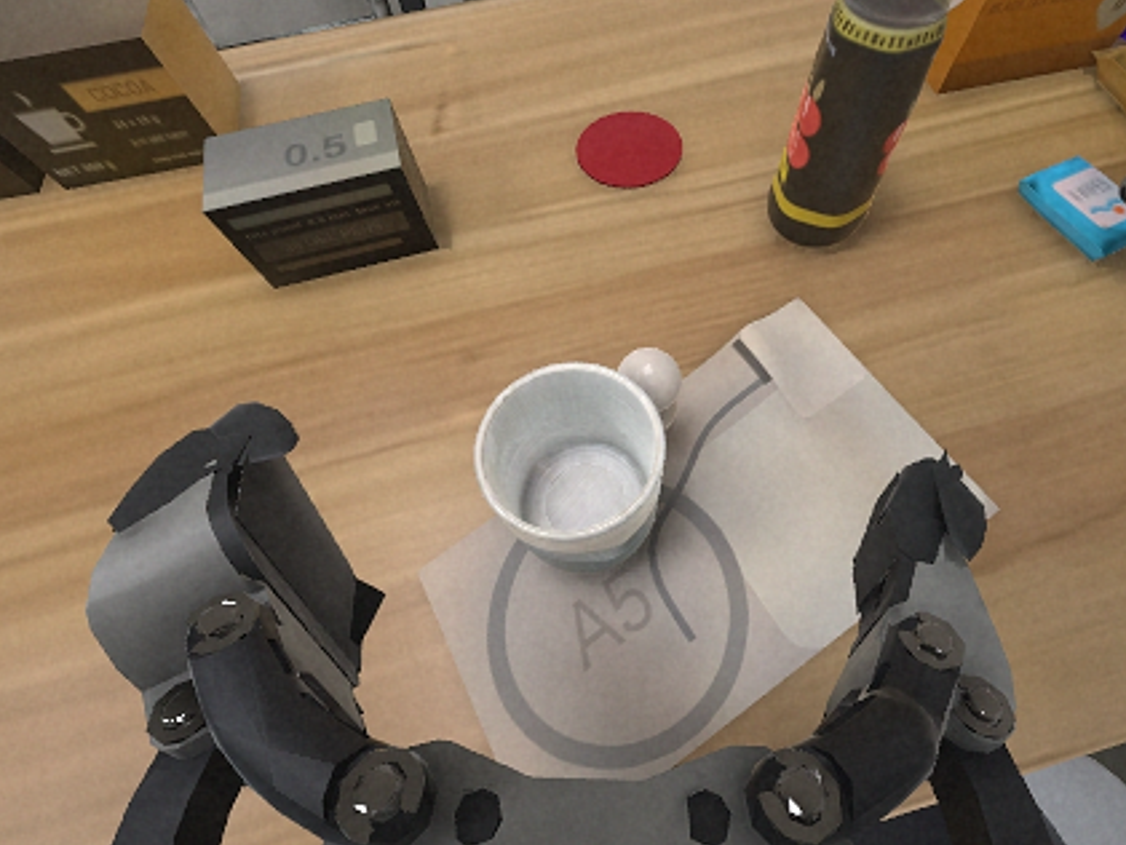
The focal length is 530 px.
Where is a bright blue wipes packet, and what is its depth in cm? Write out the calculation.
Location: (1100, 217)
Opposite edges: (1062, 234), (1109, 181)
Size in pixels = sqrt((1109 - 1062)^2 + (234 - 181)^2) = 71 px
Real size ≈ 5.1 cm
Distance from the camera = focal length * real size / size in pixels = 530 * 5.1 / 71 = 38.1 cm
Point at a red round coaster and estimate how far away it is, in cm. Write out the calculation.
Location: (637, 159)
Opposite edges: (575, 151), (682, 151)
Size in pixels = 682 - 575 = 107 px
Real size ≈ 9.1 cm
Distance from the camera = focal length * real size / size in pixels = 530 * 9.1 / 107 = 45.1 cm
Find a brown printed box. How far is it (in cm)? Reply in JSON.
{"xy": [119, 65], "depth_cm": 39.4}
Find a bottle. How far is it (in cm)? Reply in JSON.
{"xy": [843, 81], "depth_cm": 30.0}
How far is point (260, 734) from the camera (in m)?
0.058
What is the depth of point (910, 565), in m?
0.094
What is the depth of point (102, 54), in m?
0.386
